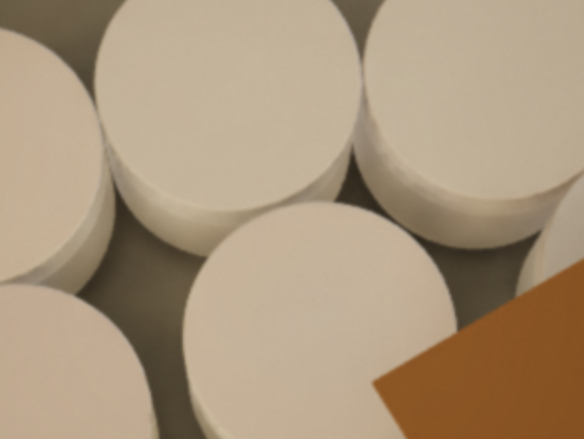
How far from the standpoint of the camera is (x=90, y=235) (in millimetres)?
872

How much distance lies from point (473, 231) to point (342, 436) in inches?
4.66

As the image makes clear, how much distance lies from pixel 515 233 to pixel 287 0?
138mm

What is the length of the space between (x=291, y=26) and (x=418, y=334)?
0.127 meters

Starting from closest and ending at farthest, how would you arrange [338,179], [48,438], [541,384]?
[541,384] < [48,438] < [338,179]

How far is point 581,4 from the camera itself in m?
0.865

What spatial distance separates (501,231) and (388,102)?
8.4 centimetres

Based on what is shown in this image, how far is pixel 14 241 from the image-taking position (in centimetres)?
83.9

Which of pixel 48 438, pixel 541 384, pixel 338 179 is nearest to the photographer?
pixel 541 384

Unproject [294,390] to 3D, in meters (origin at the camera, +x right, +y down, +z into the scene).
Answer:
(0.001, 0.062, 0.829)

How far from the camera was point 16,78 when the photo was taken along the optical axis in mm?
853

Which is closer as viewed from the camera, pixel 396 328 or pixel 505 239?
pixel 396 328

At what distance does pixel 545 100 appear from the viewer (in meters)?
0.856

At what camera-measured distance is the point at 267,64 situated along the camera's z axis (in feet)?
2.810

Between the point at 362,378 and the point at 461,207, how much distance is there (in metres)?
0.082

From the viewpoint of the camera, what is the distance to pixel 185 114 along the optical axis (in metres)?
0.851

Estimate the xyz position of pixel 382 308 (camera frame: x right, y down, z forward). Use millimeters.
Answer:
(33, 33, 837)

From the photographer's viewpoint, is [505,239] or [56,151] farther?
[505,239]

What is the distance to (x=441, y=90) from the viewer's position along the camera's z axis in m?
0.856

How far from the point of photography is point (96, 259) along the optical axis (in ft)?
2.996

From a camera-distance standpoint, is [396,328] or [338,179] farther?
[338,179]

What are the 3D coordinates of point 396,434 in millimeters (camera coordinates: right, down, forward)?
(38, 78, 826)

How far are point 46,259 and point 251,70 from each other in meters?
0.105
